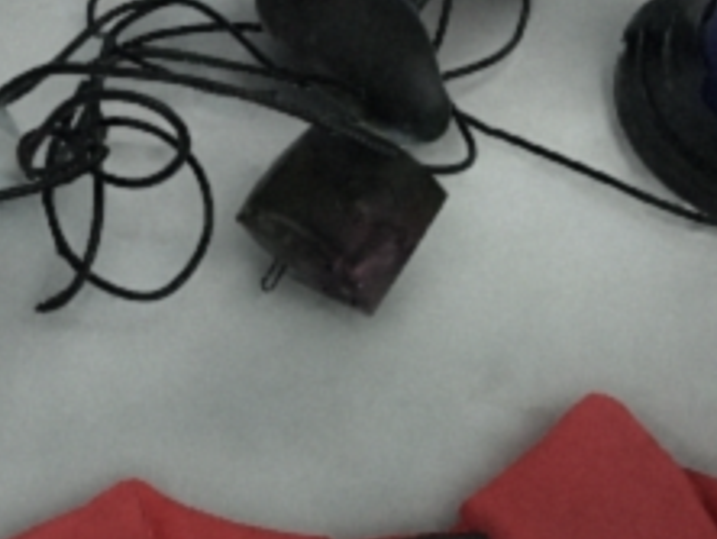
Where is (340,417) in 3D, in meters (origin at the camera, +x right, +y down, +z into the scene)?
(-0.006, 0.057, 0.328)

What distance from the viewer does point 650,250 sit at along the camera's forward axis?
364mm

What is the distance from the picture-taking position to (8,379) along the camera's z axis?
34.2cm

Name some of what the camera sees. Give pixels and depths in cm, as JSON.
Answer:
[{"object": "small black box", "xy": [373, 221], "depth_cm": 31.6}]

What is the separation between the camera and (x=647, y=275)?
0.357 meters

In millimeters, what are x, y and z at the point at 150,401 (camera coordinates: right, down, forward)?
(-79, 51, 334)

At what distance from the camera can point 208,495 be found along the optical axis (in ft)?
1.028

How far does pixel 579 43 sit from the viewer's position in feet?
1.415

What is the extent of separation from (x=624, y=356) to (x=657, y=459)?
5.6 cm

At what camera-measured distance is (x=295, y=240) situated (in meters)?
0.318

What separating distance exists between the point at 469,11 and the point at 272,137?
0.126 m

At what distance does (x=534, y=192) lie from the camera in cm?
38.3

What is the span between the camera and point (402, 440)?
1.056 feet

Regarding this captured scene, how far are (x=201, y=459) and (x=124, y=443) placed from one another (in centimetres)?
3.0
